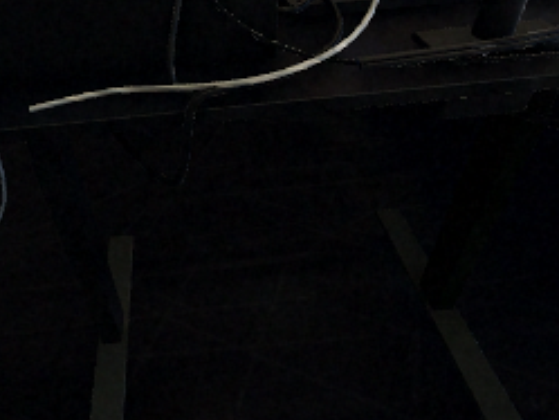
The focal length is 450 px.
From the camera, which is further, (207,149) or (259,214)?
(207,149)

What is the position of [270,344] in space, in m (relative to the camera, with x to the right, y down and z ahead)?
(-0.036, 0.330, 1.191)

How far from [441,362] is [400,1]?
3.142 ft

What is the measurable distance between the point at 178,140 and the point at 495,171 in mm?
1202

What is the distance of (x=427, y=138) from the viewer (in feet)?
6.104

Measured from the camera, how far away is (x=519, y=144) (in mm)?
851

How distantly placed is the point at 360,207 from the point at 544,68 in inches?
45.91

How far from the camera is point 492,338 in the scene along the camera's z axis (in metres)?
1.267

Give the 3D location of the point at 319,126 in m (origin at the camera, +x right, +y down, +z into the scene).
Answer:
(0.149, -0.349, 1.886)

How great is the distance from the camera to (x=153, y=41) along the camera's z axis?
0.362 m

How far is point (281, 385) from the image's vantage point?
3.686ft

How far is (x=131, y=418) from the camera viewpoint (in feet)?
3.376

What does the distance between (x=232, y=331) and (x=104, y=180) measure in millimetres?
763

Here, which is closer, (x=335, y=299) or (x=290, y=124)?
(x=335, y=299)

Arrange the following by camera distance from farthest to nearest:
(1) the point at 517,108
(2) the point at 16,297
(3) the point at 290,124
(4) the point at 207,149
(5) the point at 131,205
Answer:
(3) the point at 290,124, (4) the point at 207,149, (5) the point at 131,205, (2) the point at 16,297, (1) the point at 517,108

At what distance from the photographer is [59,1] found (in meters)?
0.318

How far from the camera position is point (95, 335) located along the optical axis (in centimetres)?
115.6
